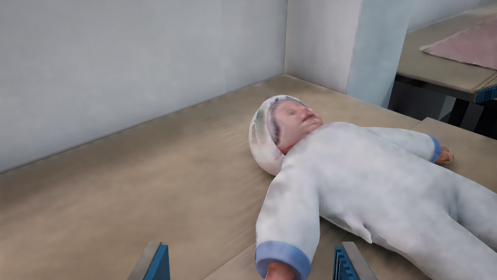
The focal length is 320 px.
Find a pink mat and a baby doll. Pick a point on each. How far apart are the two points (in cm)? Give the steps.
Pink mat: at (477, 47), depth ≈ 112.3 cm
Baby doll: at (446, 236), depth ≈ 30.4 cm
Offset in the image plane ≈ 74.7 cm
Depth offset = 112.3 − 30.4 = 81.9 cm
Distance = √(offset in the image plane² + depth offset²) = √(74.7² + 81.9²) = 110.8 cm
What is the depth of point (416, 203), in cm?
33.3
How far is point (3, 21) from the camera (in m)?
0.461
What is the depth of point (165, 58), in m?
0.653
